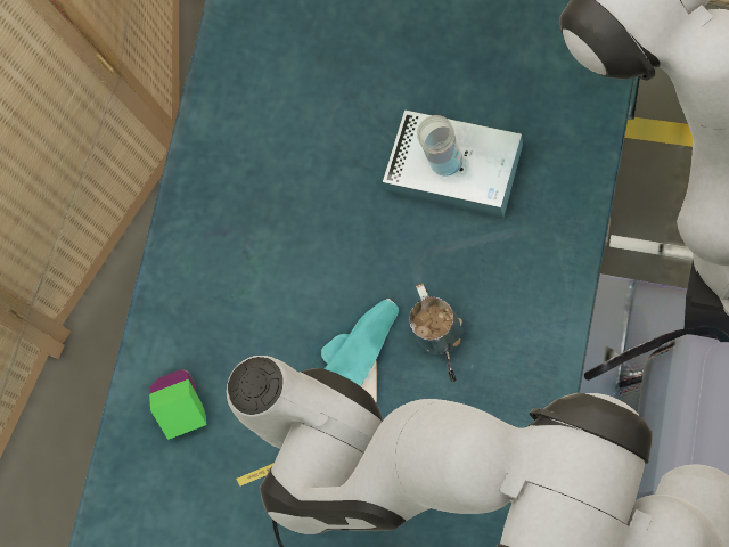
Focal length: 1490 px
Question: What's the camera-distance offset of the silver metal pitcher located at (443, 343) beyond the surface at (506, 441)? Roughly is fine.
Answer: Approximately 0.7 metres.

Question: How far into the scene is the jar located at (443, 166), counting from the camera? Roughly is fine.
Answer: Approximately 2.2 metres.

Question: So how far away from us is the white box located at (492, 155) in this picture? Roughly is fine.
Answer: Approximately 2.2 metres.

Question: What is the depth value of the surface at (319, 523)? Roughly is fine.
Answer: Approximately 1.7 metres.

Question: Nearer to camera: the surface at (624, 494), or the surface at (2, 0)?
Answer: The surface at (624, 494).

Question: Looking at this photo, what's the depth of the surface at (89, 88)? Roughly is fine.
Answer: Approximately 2.8 metres.

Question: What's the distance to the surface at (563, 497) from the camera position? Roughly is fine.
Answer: Approximately 1.4 metres.

